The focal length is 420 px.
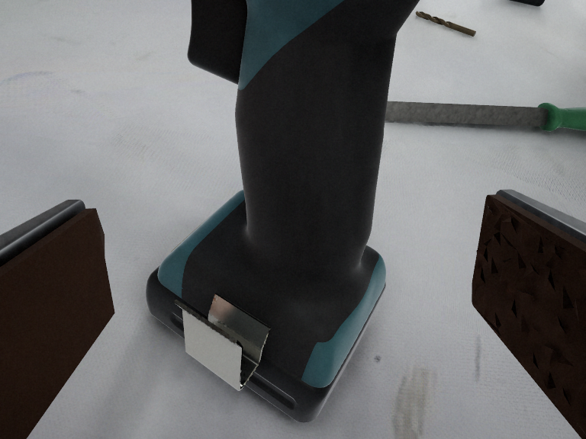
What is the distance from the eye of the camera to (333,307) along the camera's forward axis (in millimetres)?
142

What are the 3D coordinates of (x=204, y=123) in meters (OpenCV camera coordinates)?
(-0.064, -0.069, 0.301)

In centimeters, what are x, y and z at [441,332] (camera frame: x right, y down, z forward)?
(7.0, 5.3, 19.8)

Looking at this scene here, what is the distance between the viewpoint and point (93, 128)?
282mm

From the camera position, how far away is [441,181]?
0.927 feet

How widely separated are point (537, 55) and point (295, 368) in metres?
0.481

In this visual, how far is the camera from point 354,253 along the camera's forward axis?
0.132 meters

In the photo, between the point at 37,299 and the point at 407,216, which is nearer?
the point at 37,299

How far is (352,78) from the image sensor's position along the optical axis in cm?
9.5

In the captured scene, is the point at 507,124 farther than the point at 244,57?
Yes

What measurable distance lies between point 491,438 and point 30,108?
0.332 m

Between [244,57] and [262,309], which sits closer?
[244,57]

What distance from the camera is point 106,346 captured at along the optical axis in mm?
176

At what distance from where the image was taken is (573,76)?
1.423 ft

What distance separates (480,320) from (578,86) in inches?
13.33

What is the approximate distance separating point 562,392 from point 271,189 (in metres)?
0.082

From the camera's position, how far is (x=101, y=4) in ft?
1.423
